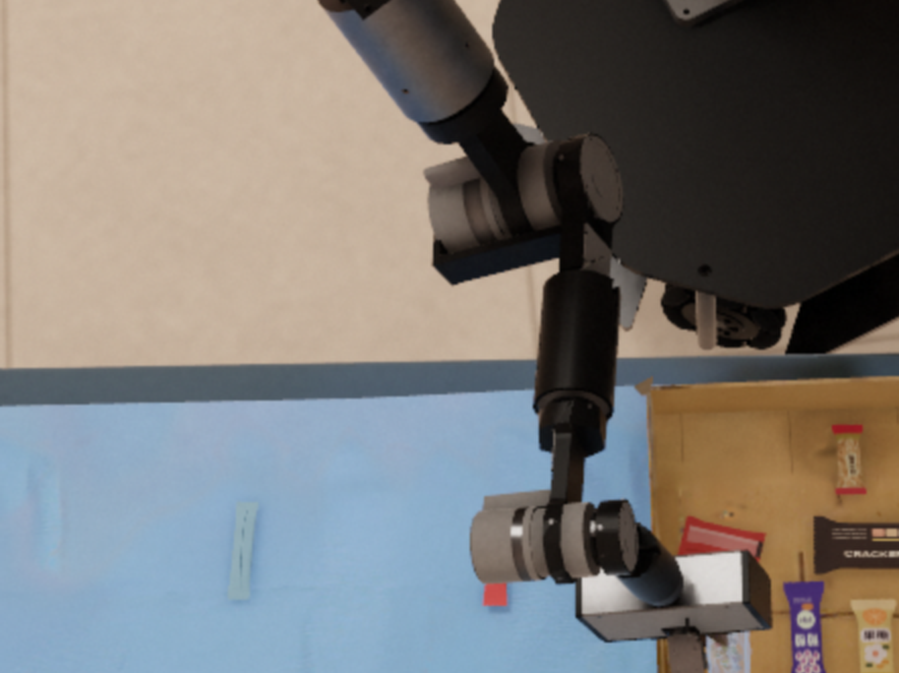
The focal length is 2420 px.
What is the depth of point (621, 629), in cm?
194.7
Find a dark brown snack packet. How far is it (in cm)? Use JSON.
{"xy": [897, 545], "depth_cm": 217.2}
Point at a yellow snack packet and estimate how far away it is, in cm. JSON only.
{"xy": [875, 661], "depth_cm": 214.3}
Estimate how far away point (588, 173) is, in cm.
195.2
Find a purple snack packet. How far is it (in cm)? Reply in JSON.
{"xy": [810, 659], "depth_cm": 214.5}
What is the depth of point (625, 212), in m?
2.385
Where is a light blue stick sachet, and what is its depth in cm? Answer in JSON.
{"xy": [245, 543], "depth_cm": 226.4}
